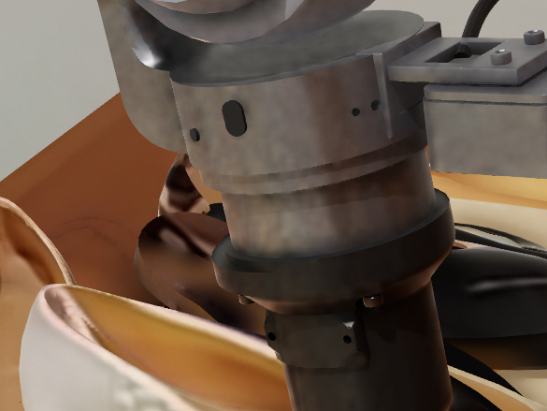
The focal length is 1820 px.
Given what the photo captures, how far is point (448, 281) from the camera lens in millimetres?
825

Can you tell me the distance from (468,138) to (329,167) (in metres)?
0.041

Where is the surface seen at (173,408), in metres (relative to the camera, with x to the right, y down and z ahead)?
(-0.039, 0.078, 0.701)

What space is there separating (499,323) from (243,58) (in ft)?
1.035

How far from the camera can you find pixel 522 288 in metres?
0.816

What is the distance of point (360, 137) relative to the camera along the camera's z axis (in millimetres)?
498

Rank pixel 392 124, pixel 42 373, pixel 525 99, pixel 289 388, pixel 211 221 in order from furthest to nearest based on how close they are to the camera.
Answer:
pixel 211 221 > pixel 42 373 > pixel 289 388 > pixel 392 124 > pixel 525 99

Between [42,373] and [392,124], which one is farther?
[42,373]

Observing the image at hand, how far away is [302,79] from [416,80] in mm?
31

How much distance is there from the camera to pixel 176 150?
1.786ft

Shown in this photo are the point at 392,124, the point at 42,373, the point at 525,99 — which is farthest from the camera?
the point at 42,373

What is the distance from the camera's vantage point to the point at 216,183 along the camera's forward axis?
519 millimetres

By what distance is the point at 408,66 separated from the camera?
1.619 ft

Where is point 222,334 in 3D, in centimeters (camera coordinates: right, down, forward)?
(-2.1, 5.3, 75.1)

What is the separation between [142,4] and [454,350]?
0.364m

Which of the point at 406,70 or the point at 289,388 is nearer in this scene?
the point at 406,70

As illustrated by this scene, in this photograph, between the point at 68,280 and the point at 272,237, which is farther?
the point at 68,280

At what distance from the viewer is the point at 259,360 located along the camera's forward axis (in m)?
0.755

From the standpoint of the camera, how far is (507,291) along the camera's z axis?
0.816 metres

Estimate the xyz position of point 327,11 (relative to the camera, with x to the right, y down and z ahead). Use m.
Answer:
(0.015, -0.052, 0.494)

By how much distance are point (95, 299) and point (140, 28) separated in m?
0.237

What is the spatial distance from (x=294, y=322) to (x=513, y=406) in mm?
301

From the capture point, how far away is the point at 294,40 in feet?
1.671
